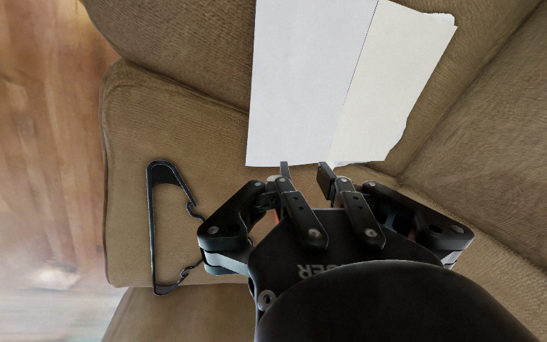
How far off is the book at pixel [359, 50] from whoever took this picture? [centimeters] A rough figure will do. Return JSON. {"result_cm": 23}
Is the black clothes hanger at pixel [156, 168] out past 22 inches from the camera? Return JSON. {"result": false}
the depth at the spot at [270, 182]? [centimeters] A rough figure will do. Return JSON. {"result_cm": 13}
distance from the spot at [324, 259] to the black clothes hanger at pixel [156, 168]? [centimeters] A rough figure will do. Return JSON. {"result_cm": 29}
